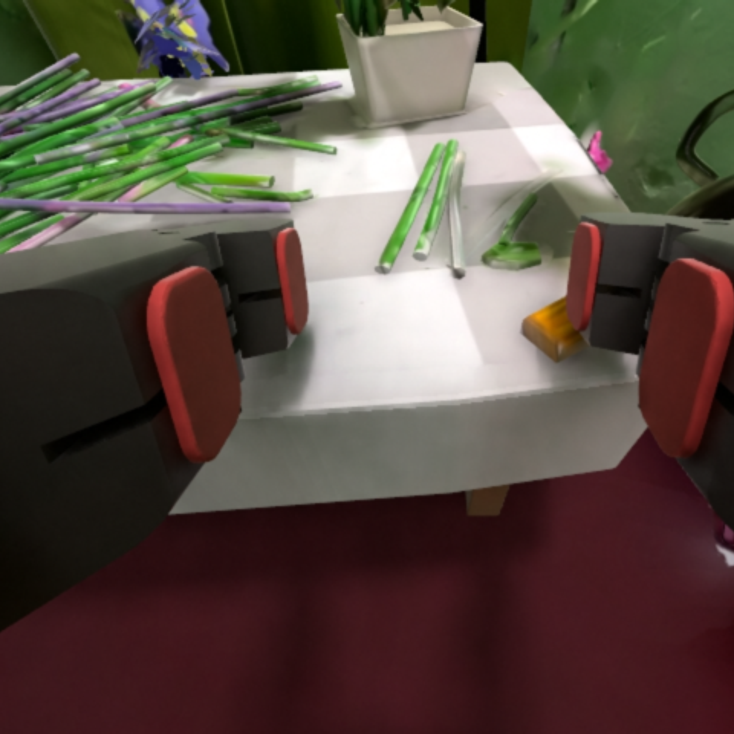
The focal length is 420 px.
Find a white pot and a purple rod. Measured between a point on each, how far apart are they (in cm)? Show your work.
White pot: pixel (428, 58), depth ≈ 30.2 cm
Purple rod: pixel (185, 208), depth ≈ 23.1 cm
Offset across the image ≈ 19.0 cm
Depth offset = 30.2 - 23.1 = 7.1 cm
Straight-line distance = sqrt(offset across the image^2 + depth offset^2) = sqrt(19.0^2 + 7.1^2) = 20.3 cm
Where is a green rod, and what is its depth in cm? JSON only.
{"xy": [213, 149], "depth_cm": 26.7}
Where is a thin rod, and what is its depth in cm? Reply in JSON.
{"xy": [142, 188], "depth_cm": 25.3}
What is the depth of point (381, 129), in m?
0.32
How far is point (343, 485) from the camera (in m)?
0.21
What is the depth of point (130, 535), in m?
0.07
